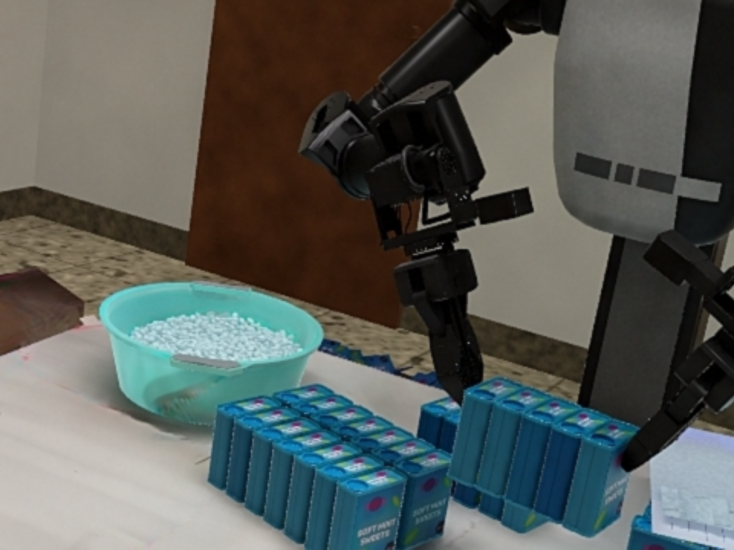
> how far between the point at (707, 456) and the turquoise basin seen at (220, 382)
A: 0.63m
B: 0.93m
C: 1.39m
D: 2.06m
A
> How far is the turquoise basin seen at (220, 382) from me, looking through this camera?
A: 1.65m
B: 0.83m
A
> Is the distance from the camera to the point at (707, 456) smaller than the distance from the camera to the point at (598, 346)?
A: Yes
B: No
A
